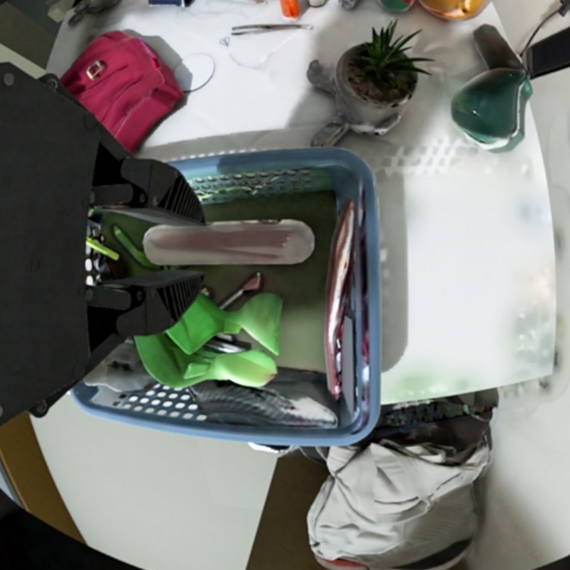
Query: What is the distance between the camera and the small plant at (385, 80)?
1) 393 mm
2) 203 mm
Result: 2
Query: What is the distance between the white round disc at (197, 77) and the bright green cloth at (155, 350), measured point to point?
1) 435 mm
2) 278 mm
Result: 2
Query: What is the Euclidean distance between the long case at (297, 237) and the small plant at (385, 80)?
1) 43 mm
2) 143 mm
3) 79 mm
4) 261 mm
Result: 2
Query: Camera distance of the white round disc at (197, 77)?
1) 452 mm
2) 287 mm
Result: 2
